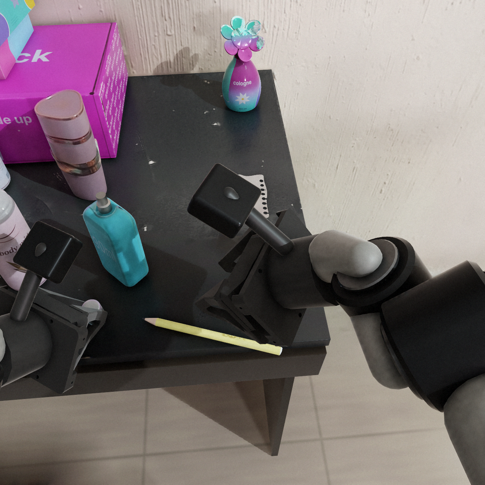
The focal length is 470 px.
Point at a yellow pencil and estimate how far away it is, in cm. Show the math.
Location: (222, 336)
Endpoints: (141, 318), (281, 351)
Span in pixels = sqrt((281 - 141)^2 + (351 - 318)^2) = 144 px
Actual span: about 16.0 cm
Distance from the camera = focal length * actual span / span in pixels = 470 * 16.0 / 144 = 52.2 cm
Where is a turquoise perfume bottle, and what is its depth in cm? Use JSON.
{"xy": [107, 238], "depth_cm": 47.8}
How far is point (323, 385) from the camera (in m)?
1.308
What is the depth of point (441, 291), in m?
0.233
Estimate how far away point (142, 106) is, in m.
0.775
